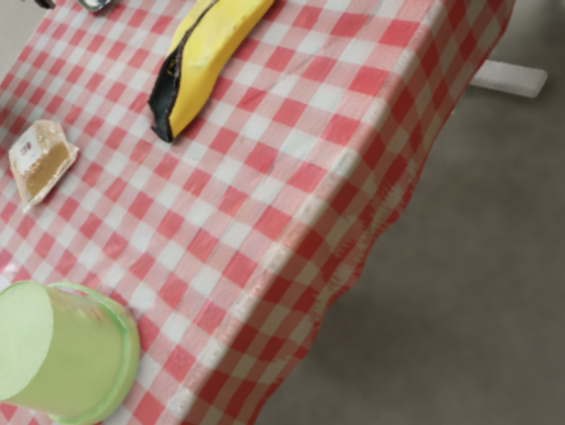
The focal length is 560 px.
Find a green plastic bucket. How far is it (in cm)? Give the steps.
Location: (19, 359)
Edge pixels: (33, 410), (66, 281)
Span in pixels = √((66 − 33)² + (410 − 281)²) = 133 px
True span ≈ 13.9 cm
Depth = focal length × true span / span in pixels = 560 × 13.9 / 133 = 58.5 cm
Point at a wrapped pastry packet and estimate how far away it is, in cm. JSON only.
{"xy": [46, 146], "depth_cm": 78.8}
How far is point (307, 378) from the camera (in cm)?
125.6
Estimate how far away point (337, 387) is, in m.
1.212
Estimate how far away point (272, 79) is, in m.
0.666
